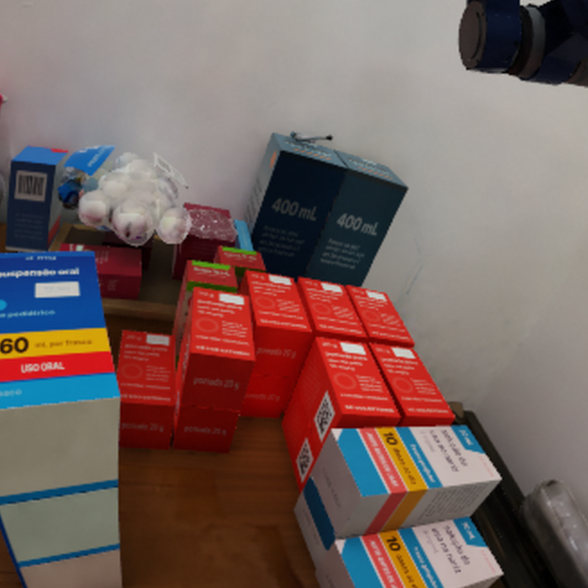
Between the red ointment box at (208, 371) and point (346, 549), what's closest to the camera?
Point (346, 549).
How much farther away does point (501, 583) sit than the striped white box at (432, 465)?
306 mm.
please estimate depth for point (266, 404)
387 mm.
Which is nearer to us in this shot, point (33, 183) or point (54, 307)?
Point (54, 307).
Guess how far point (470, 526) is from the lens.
294 mm.
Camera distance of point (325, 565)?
267 mm.
